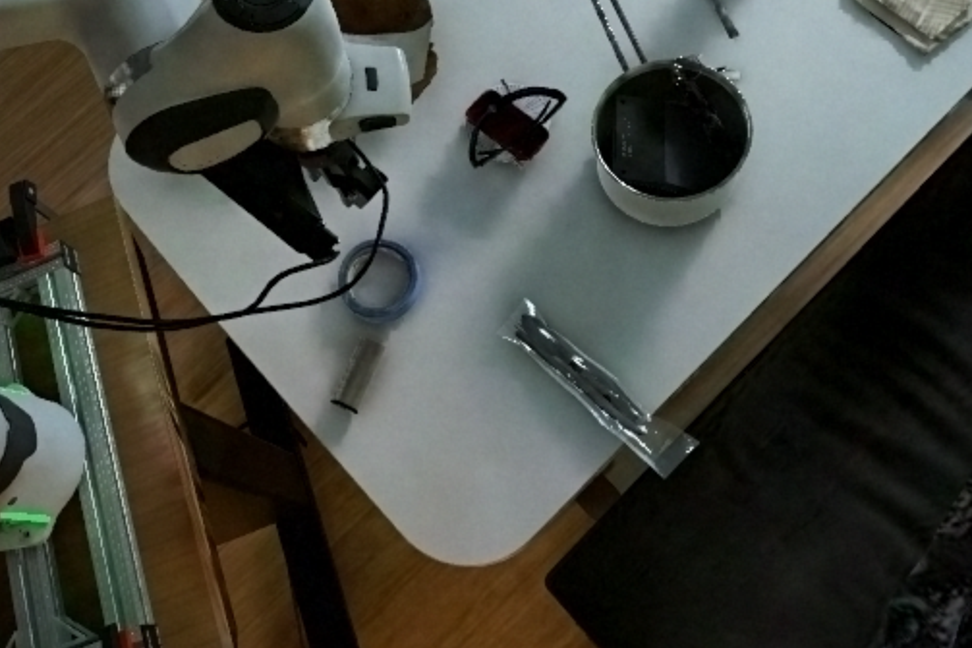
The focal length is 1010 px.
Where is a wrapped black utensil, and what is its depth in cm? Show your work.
Location: (617, 416)
Opposite edges: (509, 317), (682, 460)
Apparent size = √((682 - 509)² + (460 - 317)²) = 224 px
Actual size ≈ 23.6 cm
Distance from the camera = focal length · actual size / apparent size = 1010 · 23.6 / 224 = 106.4 cm
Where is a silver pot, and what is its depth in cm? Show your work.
Location: (657, 209)
Opposite edges: (599, 98), (737, 90)
Apparent size = √((737 - 599)² + (98 - 90)²) = 138 px
Actual size ≈ 14.8 cm
Distance from the camera = focal length · actual size / apparent size = 1010 · 14.8 / 138 = 108.3 cm
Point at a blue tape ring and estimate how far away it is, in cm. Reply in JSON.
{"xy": [416, 281], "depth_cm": 117.7}
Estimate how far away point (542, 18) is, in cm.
129.3
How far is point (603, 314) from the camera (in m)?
1.143
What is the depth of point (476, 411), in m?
1.134
